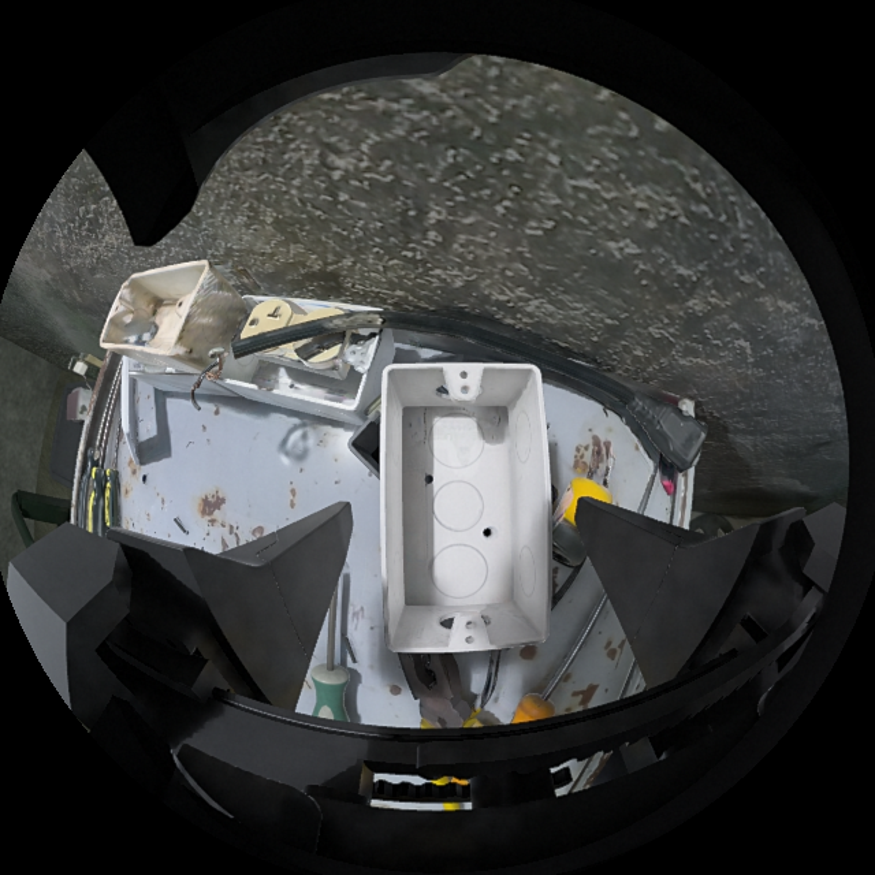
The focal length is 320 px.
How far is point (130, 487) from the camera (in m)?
0.19
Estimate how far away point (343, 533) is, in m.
0.10
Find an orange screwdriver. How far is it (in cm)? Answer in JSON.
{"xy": [546, 708], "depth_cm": 14.1}
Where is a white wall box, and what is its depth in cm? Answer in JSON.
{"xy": [443, 439], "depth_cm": 15.4}
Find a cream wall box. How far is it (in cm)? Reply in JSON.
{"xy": [198, 304], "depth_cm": 12.2}
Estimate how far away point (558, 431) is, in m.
0.20
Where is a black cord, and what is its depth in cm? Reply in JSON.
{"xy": [674, 440], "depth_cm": 15.2}
